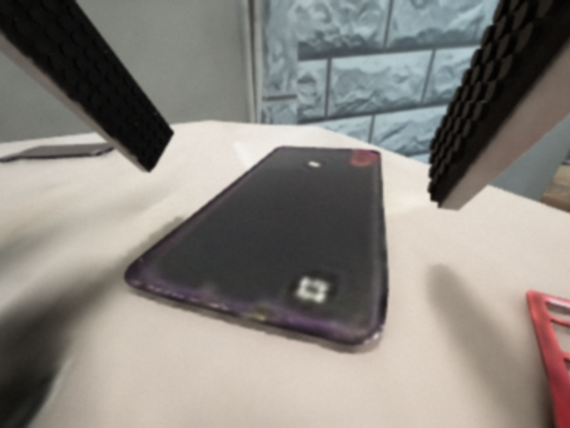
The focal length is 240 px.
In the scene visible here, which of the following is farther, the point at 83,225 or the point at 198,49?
the point at 198,49

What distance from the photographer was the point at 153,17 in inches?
11.30

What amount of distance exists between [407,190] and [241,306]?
10.9 centimetres

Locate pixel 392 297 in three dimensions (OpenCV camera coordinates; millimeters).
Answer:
(30, 24, 74)

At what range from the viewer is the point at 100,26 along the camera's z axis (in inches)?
10.70

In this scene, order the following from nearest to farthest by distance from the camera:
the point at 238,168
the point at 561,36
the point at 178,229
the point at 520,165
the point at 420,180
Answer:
the point at 561,36 → the point at 178,229 → the point at 420,180 → the point at 238,168 → the point at 520,165

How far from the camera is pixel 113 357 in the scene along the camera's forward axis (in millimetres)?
55

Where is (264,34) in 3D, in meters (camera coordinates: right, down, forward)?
(-0.033, -0.256, 0.341)

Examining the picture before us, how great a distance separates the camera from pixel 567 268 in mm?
87

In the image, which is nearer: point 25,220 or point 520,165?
point 25,220

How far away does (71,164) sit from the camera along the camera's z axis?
0.615 feet

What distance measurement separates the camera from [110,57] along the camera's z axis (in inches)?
2.66

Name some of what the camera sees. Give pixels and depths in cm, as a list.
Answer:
- dark grey flat strip [92,149]: 21.2 cm
- black rounded rectangular panel [235,253]: 8.8 cm

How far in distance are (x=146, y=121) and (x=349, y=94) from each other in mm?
416

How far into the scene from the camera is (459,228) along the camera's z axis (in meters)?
0.106

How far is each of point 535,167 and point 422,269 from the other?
2.807 feet

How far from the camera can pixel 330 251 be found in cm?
8.9

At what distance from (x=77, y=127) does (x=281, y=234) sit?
386mm
